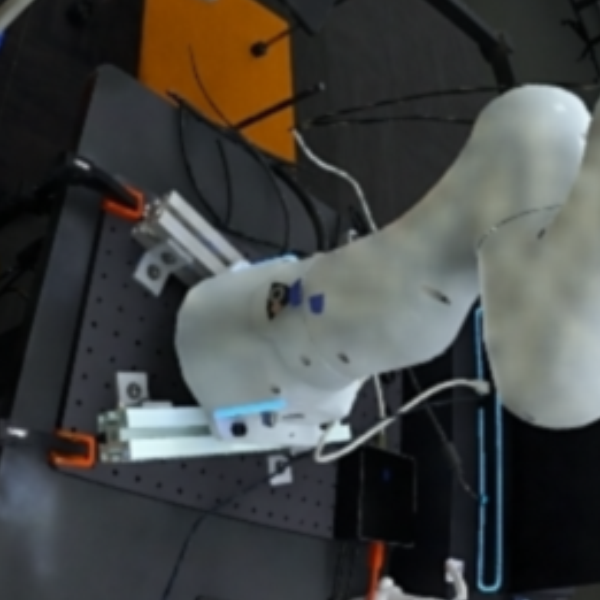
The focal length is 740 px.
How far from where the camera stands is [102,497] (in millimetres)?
638

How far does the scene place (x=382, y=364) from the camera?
1.920 feet

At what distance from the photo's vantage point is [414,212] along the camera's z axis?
1.810 feet

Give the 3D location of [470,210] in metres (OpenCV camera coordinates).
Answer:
(0.122, -0.061, 0.519)

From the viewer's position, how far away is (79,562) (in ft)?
1.981

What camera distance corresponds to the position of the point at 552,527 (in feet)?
2.871

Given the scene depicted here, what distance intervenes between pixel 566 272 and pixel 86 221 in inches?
18.08

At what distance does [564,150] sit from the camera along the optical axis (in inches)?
19.16

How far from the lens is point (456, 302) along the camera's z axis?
1.885ft

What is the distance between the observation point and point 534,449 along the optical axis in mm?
948

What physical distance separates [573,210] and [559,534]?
582 mm

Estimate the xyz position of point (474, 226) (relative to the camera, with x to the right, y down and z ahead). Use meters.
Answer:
(0.125, -0.050, 0.520)

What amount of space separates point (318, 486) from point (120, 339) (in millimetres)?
307

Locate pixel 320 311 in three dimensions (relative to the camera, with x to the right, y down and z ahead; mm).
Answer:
(16, 9, 582)

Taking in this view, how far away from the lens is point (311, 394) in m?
0.653
